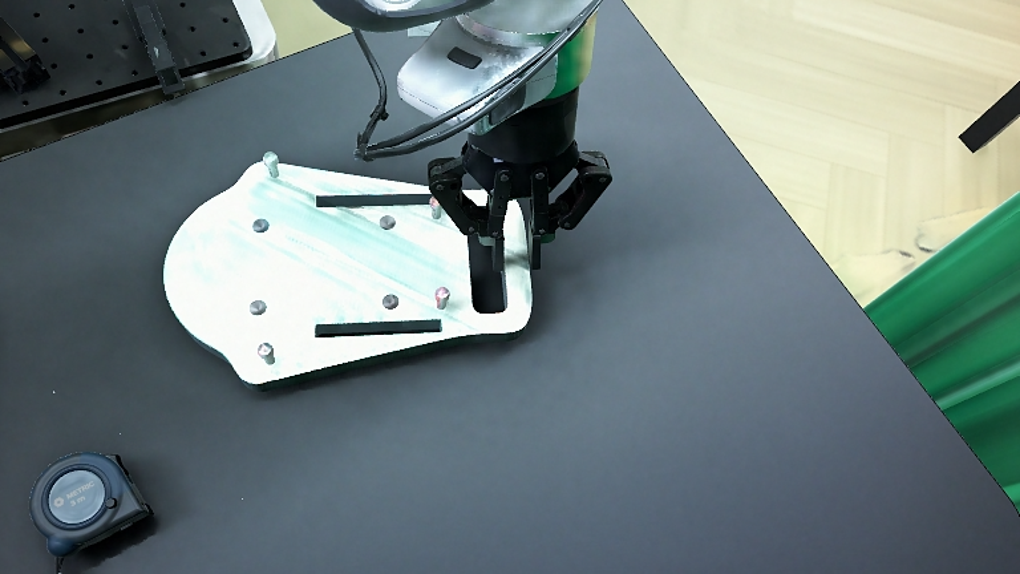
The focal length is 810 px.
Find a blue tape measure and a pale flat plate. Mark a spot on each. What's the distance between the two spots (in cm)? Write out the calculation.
Blue tape measure: pixel (68, 508), depth: about 53.2 cm
Pale flat plate: pixel (227, 254), depth: about 62.9 cm
Gap across the image: about 18.4 cm
Depth gap = 62.9 - 53.2 = 9.7 cm
Total distance = sqrt(gap across the image^2 + depth gap^2) = sqrt(18.4^2 + 9.7^2) = 20.8 cm
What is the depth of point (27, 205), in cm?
64.9
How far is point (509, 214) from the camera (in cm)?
67.1
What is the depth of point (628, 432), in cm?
63.1
